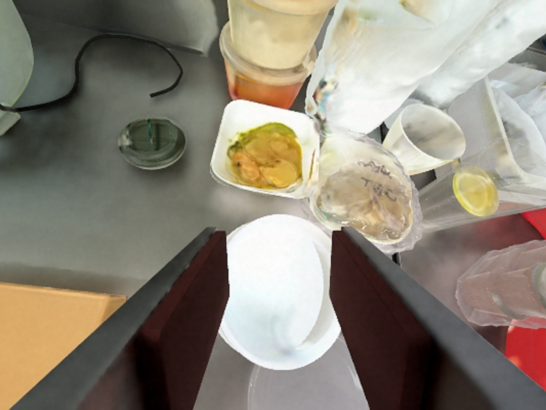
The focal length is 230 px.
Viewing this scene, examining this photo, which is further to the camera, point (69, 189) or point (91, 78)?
point (91, 78)

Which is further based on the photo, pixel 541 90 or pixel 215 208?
pixel 541 90

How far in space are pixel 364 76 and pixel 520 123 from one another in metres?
0.254

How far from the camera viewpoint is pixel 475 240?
38.9 centimetres

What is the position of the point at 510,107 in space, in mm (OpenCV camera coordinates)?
(360, -149, 354)

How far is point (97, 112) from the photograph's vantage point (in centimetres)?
34.2

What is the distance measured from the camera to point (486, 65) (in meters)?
0.312

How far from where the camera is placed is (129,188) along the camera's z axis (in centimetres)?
30.8

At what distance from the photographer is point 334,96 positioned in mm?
317

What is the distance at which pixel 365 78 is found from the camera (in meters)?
0.281

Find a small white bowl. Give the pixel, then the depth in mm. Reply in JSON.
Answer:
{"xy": [270, 285], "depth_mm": 199}

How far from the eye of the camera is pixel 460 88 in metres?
0.346

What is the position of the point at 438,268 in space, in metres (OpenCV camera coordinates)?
(0.254, 0.097, 0.355)

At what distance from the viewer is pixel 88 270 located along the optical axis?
0.858 feet

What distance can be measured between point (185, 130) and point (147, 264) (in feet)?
0.698

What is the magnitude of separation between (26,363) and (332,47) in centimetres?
43.0

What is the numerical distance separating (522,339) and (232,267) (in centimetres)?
40.0

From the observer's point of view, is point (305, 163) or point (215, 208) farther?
point (305, 163)
